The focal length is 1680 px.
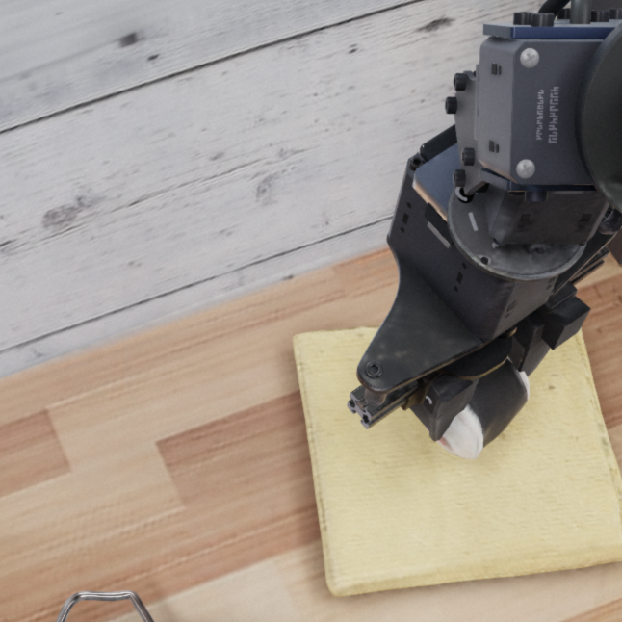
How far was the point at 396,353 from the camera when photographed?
48.9 cm

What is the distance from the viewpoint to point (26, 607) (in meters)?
0.55

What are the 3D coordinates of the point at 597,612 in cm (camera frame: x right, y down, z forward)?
(9.3, 9.8, 54.6)

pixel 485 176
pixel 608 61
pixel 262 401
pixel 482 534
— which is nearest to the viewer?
pixel 608 61

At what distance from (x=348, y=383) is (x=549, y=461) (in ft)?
0.25

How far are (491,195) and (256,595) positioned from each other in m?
0.18

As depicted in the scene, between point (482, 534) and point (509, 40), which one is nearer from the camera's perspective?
point (509, 40)

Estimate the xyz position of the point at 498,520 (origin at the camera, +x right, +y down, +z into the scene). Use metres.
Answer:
(0.062, 0.070, 0.558)

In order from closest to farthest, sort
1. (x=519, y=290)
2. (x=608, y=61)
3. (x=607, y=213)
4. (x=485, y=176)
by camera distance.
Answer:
(x=608, y=61)
(x=485, y=176)
(x=519, y=290)
(x=607, y=213)

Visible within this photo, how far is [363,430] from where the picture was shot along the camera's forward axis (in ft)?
1.91

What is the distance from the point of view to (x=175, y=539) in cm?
56.7

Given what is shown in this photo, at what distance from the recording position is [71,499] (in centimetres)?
57.9

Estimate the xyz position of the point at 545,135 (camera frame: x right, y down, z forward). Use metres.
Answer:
(0.047, -0.035, 0.336)

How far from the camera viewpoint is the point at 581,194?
0.43 m

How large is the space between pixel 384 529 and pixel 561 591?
62 mm

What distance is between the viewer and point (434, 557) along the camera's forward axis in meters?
0.55

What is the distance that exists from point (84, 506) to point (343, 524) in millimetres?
91

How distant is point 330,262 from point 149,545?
13.8 centimetres

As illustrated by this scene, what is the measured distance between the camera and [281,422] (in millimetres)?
596

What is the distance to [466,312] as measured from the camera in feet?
1.61

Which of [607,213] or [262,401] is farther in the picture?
[262,401]

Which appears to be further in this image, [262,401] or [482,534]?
[262,401]

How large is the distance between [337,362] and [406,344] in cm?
11.1
